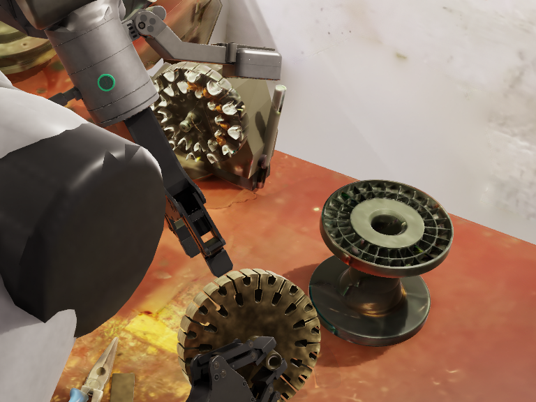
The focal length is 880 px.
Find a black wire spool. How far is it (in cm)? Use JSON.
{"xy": [368, 283], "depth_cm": 95.6}
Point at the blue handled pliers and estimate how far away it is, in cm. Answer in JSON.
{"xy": [100, 380], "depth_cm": 88.7}
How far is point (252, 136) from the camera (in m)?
1.056
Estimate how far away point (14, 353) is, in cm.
30.8
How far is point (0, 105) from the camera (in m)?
0.320
